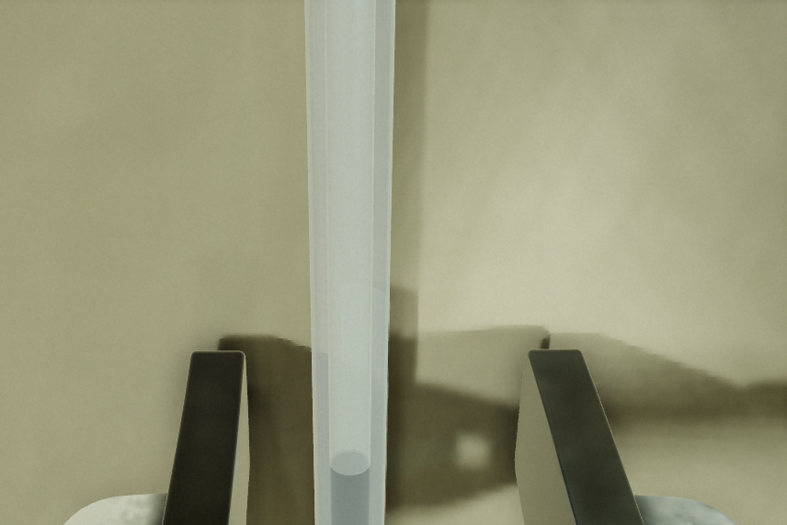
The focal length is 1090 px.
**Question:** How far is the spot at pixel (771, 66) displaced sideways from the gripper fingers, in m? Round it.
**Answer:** right by 0.05 meters

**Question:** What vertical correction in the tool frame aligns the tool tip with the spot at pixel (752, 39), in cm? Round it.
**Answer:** up by 5 centimeters

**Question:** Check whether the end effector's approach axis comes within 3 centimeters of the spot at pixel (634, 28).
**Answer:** no

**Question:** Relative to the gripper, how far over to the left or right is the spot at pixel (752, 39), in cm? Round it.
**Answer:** right by 4 centimeters

